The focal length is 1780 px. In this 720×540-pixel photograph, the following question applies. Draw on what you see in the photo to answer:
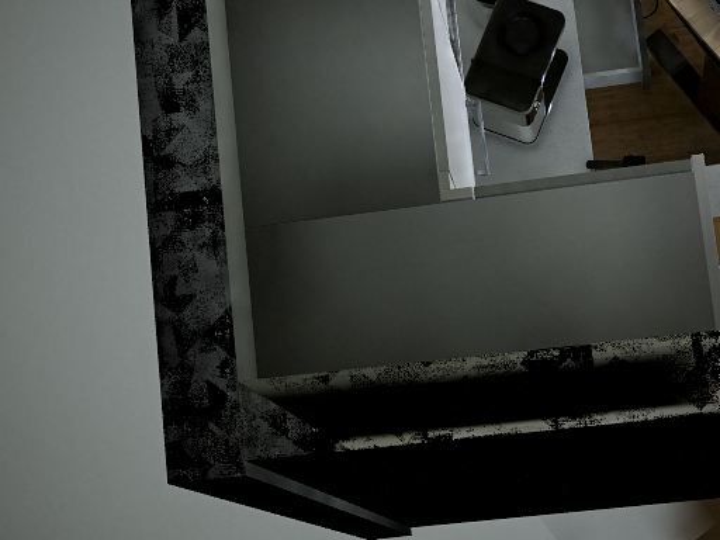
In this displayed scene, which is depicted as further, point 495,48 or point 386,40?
point 495,48

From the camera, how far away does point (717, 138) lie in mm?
5405

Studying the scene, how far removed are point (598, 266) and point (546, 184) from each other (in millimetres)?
169

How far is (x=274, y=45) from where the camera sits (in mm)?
3191

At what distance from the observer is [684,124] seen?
5427 millimetres

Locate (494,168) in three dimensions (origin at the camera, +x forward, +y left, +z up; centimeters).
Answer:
(454.4, -34.2, 26.0)

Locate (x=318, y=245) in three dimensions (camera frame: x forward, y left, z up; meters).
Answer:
(3.112, 0.072, 0.043)

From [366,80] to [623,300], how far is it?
0.597 m

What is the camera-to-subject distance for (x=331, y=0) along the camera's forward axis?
3.192m

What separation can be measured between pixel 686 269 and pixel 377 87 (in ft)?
2.056

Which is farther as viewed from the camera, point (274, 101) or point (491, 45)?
point (491, 45)

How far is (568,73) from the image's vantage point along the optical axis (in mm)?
4563

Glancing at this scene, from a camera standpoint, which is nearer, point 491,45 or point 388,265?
point 388,265

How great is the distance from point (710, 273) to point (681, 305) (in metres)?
0.075

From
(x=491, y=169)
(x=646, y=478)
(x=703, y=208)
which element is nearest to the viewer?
(x=703, y=208)

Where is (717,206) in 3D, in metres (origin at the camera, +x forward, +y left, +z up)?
(4.449, -0.892, 0.160)

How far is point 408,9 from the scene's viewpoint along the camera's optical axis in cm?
317.0

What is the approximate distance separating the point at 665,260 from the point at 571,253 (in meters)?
0.159

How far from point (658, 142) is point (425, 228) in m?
2.487

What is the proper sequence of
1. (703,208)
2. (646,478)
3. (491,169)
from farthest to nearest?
(491,169), (646,478), (703,208)

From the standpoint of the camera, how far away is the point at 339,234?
10.206 ft

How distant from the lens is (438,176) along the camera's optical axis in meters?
3.106

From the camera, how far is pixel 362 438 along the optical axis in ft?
12.921
